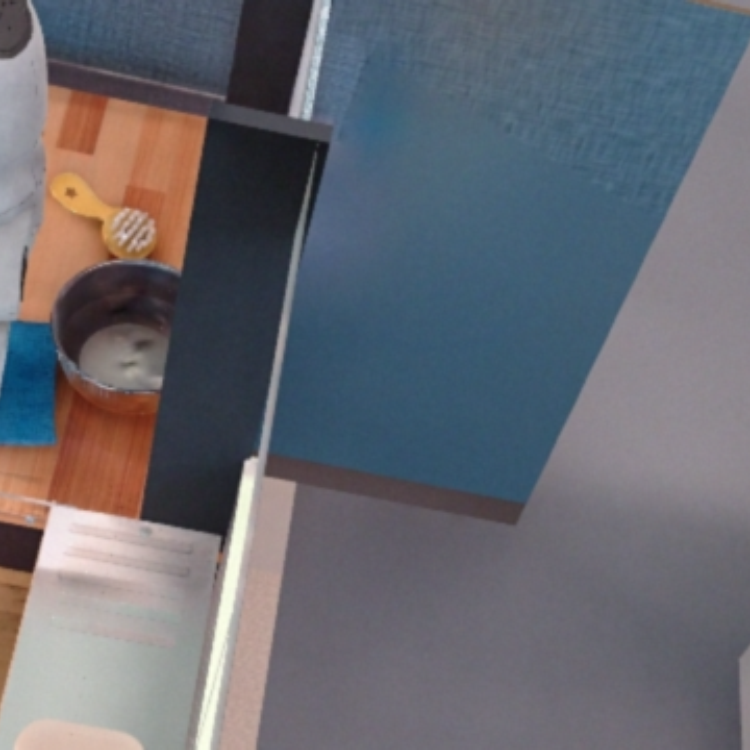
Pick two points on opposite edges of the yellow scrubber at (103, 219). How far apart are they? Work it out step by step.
Physical size ~ 9.1 cm
Edge pixels: (50, 191), (153, 246)
Size in the image = sqrt((153 - 50)**2 + (246 - 191)**2) = 117 px
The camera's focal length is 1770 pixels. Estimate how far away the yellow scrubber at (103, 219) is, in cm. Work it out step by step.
Distance = focal length * physical size / size in the image = 1770 * 9.1 / 117 = 137.7 cm
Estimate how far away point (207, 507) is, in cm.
112.2
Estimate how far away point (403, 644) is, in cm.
173.8
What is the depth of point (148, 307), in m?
1.262
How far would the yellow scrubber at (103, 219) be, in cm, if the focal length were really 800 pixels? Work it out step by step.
Distance = focal length * physical size / size in the image = 800 * 9.1 / 117 = 62.2 cm
